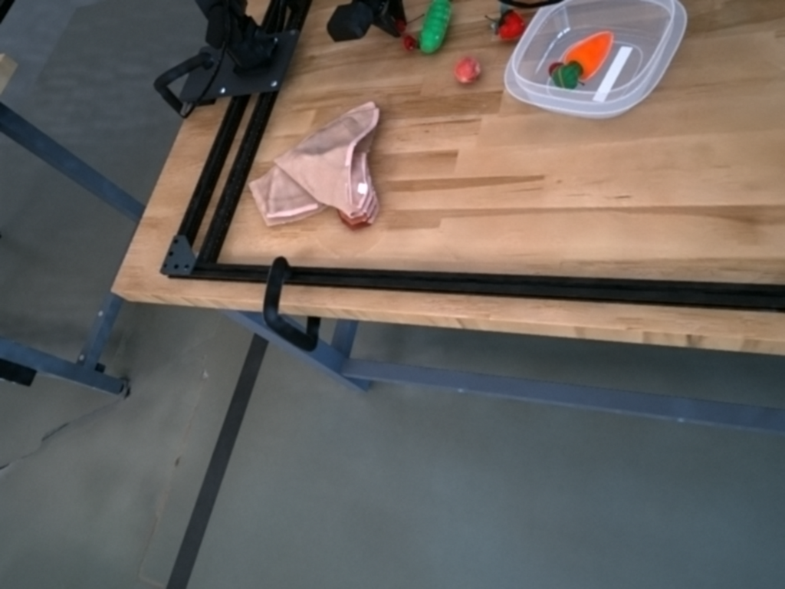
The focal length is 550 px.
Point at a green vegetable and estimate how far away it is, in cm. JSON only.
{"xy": [437, 14], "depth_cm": 78.9}
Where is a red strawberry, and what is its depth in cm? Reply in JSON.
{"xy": [517, 24], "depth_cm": 73.0}
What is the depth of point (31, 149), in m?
1.541
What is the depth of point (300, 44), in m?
0.933
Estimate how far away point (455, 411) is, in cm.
136.7
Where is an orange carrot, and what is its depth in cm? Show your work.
Pixel: (577, 64)
Edge pixels: (572, 48), (595, 71)
Apparent span = √((595 − 572)² + (71 − 48)²) = 33 px
Physical span ≈ 3.9 cm
Distance = focal length × physical span / apparent span = 550 × 3.9 / 33 = 65.0 cm
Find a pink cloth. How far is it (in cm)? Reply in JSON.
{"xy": [278, 193], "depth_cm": 77.6}
